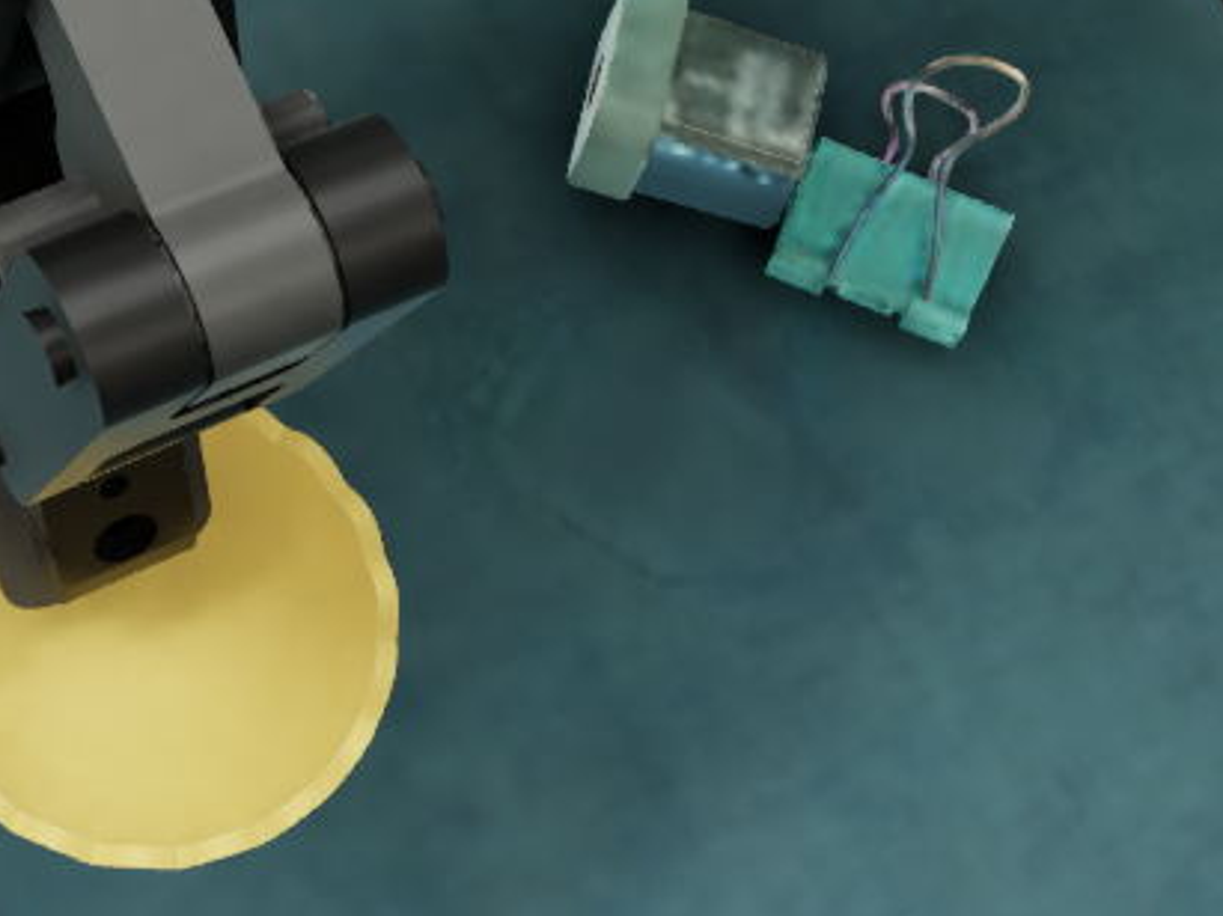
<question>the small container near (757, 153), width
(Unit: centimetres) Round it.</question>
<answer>2</answer>
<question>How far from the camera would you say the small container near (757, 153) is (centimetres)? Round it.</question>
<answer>40</answer>
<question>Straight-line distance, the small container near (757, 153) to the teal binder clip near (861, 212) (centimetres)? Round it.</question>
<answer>2</answer>
